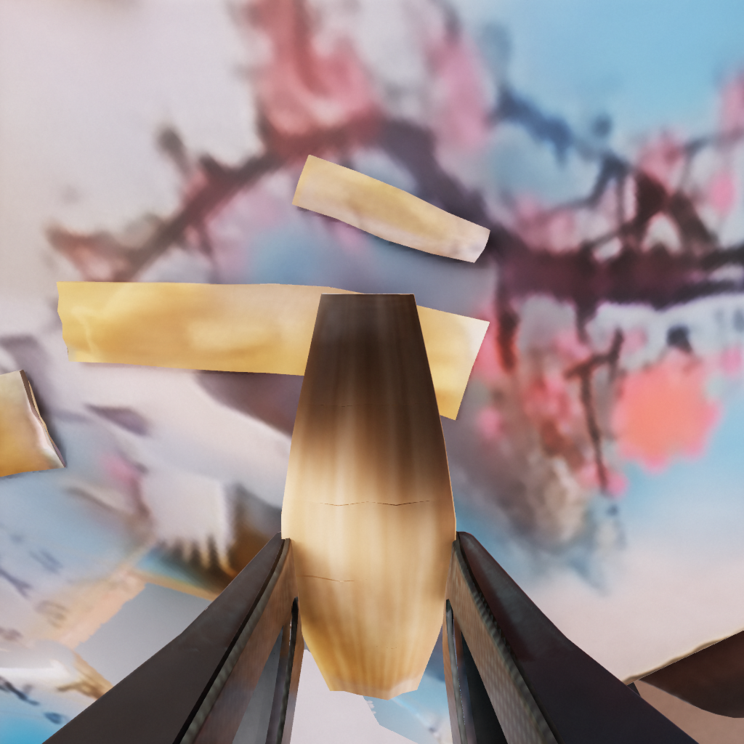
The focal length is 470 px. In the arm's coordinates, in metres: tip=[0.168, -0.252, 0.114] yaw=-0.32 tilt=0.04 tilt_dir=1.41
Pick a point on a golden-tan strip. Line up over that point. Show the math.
Golden-tan strip: at (186, 317)
Going straight down, the gripper lands at: (370, 452)
Offset right in the picture ≈ -0.045 m
Offset up in the picture ≈ 0.040 m
Picture right, in the arm's axes = (cos(yaw), sin(yaw)) = (cos(-0.32), sin(-0.32)) = (0.949, -0.315)
Picture up, in the arm's axes = (-sin(yaw), cos(yaw)) = (0.315, 0.949)
Move = offset right · picture right + offset up · picture up = -0.045 · (0.949, -0.315) + 0.040 · (0.315, 0.949) = (-0.030, 0.052) m
New position = tip + move = (0.168, -0.252) + (-0.030, 0.052) = (0.138, -0.200) m
Distance to move = √((-0.030)² + 0.052²) = 0.060 m
Lined up to begin with (within 0.02 m)? 0.060 ≥ 0.02, so no
